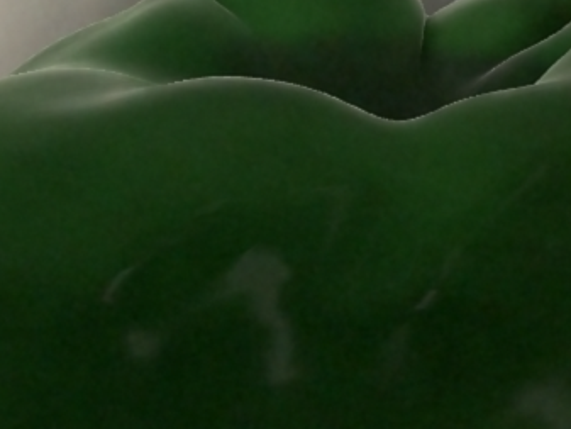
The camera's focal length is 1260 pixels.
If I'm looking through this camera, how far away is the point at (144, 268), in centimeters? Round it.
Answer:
7 centimeters.
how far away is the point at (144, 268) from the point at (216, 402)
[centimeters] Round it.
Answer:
1 centimeter.
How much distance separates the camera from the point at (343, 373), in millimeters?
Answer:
71 millimeters.
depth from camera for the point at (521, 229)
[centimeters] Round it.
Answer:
7 centimeters.
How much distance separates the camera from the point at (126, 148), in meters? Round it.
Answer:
0.07 meters.
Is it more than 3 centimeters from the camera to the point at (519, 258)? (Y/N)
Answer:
Y.
